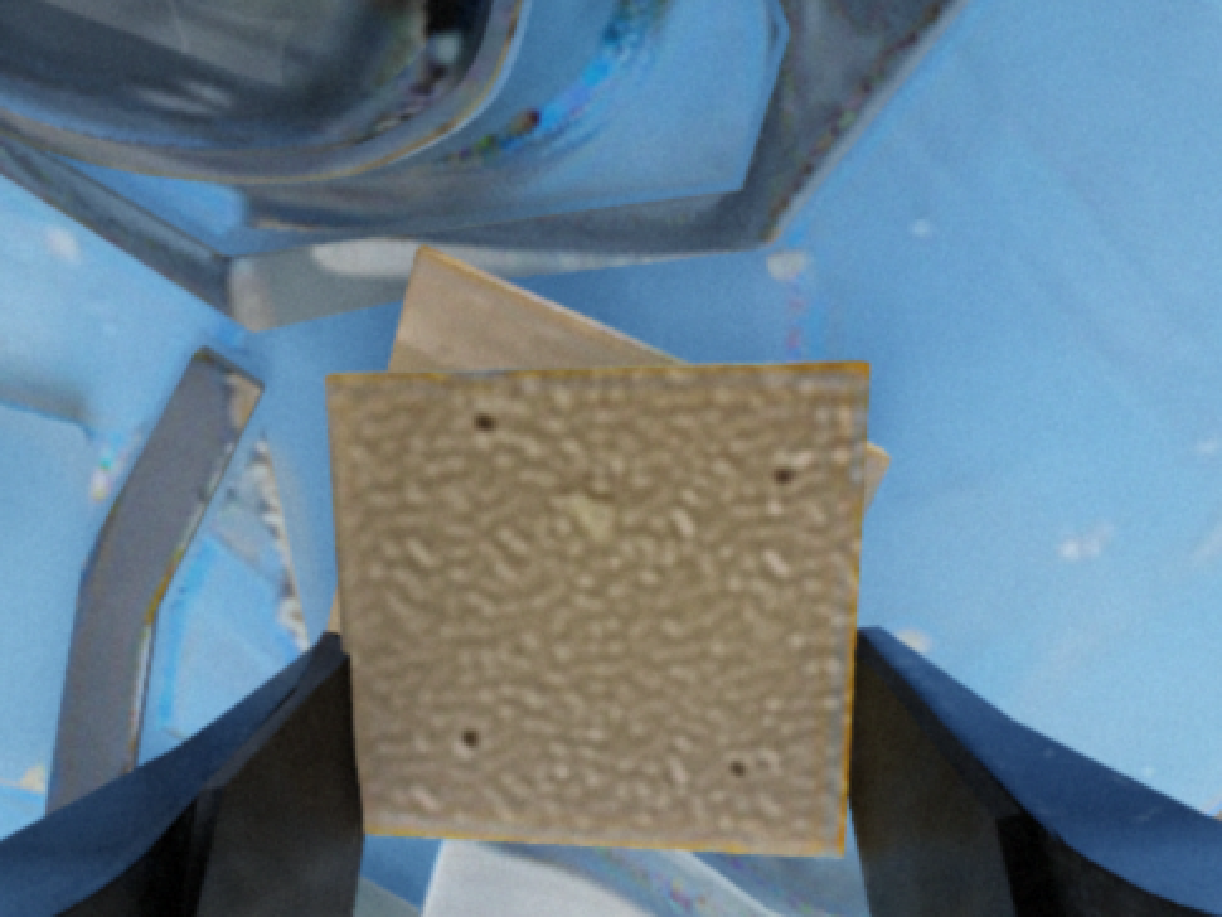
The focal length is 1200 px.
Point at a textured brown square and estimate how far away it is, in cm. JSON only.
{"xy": [603, 535], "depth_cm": 13.5}
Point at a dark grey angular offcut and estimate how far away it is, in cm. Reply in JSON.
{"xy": [880, 34], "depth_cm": 13.7}
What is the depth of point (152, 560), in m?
0.159
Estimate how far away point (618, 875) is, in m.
0.163
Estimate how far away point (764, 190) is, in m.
0.144
